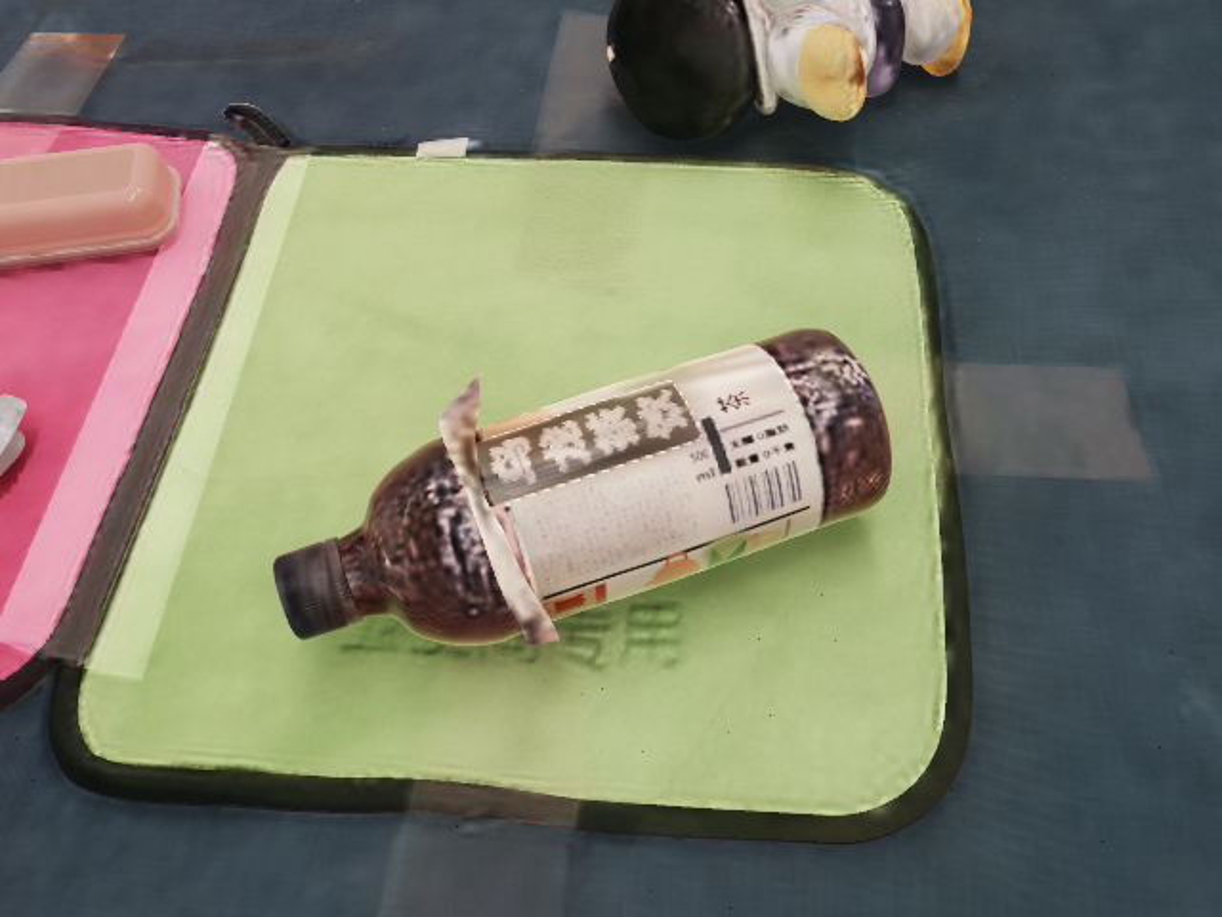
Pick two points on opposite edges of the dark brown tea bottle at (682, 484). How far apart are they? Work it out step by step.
True size: about 16.5 cm
Endpoints: (353, 530), (891, 455)
Size in pixels = sqrt((891 - 353)^2 + (530 - 455)^2) = 543 px
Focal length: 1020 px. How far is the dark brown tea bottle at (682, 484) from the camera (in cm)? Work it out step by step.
Depth = focal length * true size / size in pixels = 1020 * 16.5 / 543 = 31.0 cm
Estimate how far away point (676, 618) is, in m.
0.339
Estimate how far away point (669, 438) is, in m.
0.303
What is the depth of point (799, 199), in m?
0.452
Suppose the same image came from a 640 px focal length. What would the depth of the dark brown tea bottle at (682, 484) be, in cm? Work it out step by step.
Depth = focal length * true size / size in pixels = 640 * 16.5 / 543 = 19.4 cm
